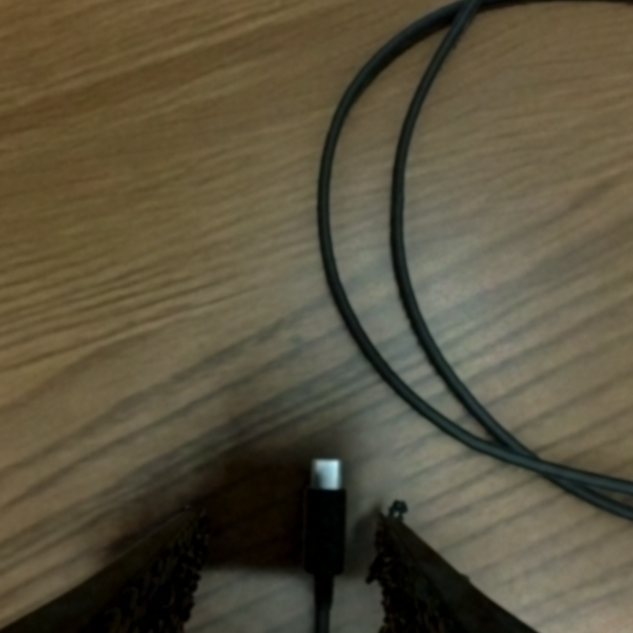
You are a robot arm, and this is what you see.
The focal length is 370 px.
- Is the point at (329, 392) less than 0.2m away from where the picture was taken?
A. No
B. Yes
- B. Yes
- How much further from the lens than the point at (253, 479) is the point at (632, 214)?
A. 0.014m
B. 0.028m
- B. 0.028m
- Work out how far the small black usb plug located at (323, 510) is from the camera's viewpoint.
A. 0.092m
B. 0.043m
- A. 0.092m
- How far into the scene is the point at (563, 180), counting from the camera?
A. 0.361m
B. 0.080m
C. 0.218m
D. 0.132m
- D. 0.132m
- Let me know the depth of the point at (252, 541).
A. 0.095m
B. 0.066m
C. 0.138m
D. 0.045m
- A. 0.095m
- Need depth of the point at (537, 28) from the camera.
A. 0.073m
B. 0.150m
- B. 0.150m
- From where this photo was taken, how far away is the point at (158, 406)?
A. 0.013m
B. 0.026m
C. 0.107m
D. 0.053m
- C. 0.107m
